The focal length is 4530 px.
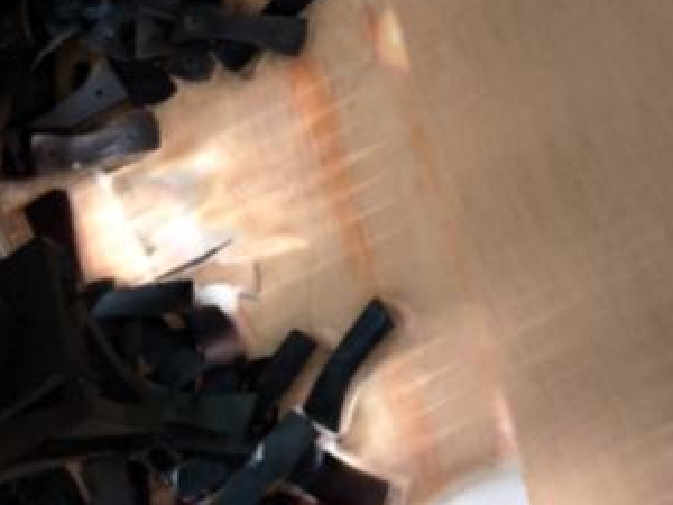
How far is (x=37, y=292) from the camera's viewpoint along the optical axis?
5.916 feet

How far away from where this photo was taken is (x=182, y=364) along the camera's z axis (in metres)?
1.923

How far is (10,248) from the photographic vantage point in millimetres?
2000

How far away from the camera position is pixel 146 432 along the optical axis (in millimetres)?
1874

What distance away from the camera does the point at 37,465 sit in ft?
6.051

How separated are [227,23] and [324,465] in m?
0.224

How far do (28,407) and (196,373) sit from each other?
12.7 centimetres

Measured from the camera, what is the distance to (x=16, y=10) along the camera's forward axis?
80.05 inches

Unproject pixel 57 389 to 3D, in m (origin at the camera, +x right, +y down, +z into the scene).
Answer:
(-0.111, 0.055, 1.806)

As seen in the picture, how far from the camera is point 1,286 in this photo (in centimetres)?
181.9

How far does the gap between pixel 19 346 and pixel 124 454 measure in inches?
4.98

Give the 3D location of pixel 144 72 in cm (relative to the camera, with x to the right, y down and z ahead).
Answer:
(-8.5, -8.0, 200.9)

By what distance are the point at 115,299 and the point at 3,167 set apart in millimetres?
104

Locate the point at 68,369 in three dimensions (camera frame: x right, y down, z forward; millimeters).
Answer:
(-105, 46, 1781)

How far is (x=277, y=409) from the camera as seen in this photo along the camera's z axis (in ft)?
6.264

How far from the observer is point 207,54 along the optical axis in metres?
2.001
